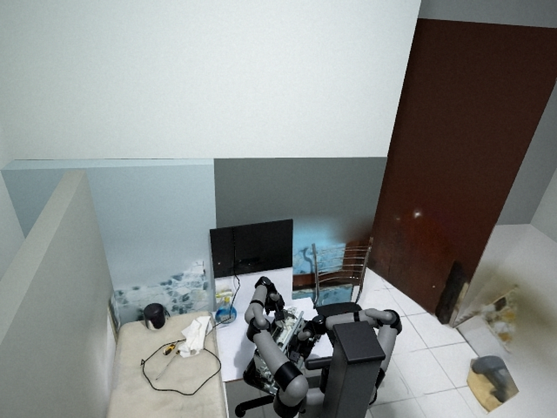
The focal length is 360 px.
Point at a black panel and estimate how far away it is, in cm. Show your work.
Location: (263, 239)
Endpoints: (211, 253), (292, 243)
Span in the image = √((292 − 211)² + (253 − 243)²) = 82 px
True span ≈ 43.6 cm
Distance from the camera = focal length × true span / span in the image = 360 × 43.6 / 82 = 191.4 cm
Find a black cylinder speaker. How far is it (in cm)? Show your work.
Location: (153, 316)
Endpoints: (145, 307), (163, 325)
Span in the image = √((163 − 145)² + (325 − 307)²) = 25 px
True span ≈ 13.5 cm
Distance from the camera = focal length × true span / span in the image = 360 × 13.5 / 25 = 194.4 cm
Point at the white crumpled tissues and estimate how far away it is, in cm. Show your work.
Location: (197, 325)
Endpoints: (184, 357), (204, 316)
Span in the image = √((204 − 184)² + (357 − 316)²) = 46 px
True span ≈ 23.8 cm
Distance from the camera = focal length × true span / span in the image = 360 × 23.8 / 46 = 186.3 cm
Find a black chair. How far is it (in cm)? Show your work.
Location: (333, 311)
Endpoints: (315, 278), (364, 276)
Span in the image = √((364 − 315)² + (278 − 276)²) = 49 px
True span ≈ 29.5 cm
Distance from the camera = focal length × true span / span in the image = 360 × 29.5 / 49 = 216.7 cm
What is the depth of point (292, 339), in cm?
161.3
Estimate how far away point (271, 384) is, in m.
1.662
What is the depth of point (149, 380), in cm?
159.9
